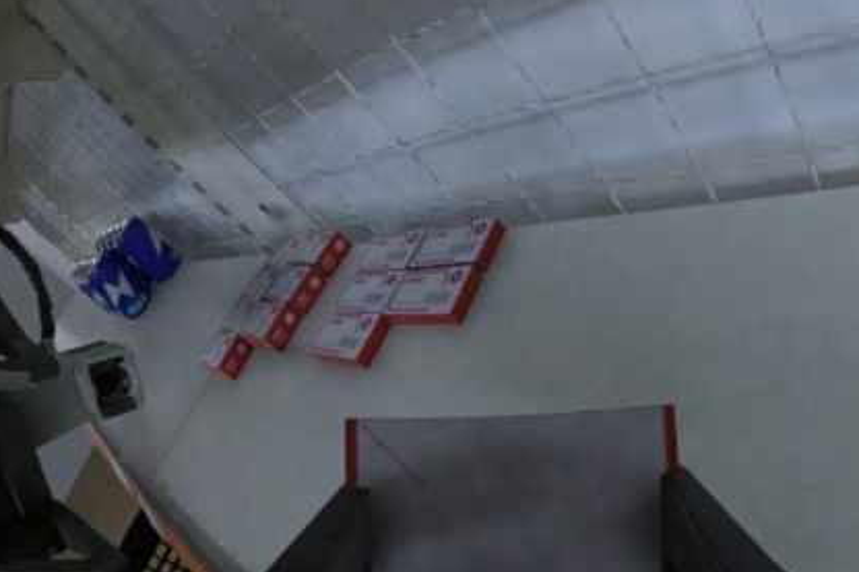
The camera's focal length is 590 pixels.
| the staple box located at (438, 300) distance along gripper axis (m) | 0.24 |
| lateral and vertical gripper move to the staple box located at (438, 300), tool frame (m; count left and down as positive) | [0.04, 0.11] |
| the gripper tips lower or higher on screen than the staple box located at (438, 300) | lower |
